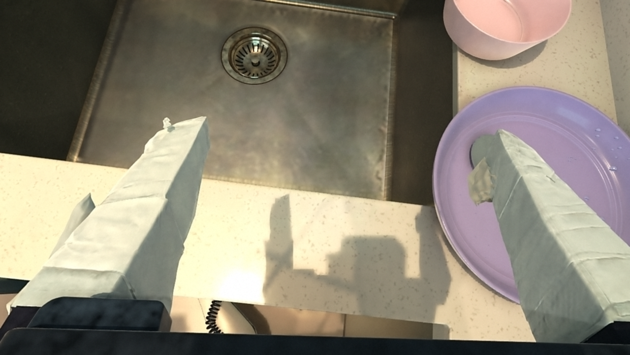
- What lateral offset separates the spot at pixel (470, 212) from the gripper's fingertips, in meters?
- right 0.126 m
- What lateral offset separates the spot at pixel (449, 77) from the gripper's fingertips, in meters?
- right 0.131 m
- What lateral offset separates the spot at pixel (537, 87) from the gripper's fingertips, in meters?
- right 0.192 m
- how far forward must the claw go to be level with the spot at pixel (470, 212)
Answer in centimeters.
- 10.2 cm
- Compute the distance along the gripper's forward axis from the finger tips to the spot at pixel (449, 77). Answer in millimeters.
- 248 mm
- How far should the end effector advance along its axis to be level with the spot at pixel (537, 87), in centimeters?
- 19.0 cm
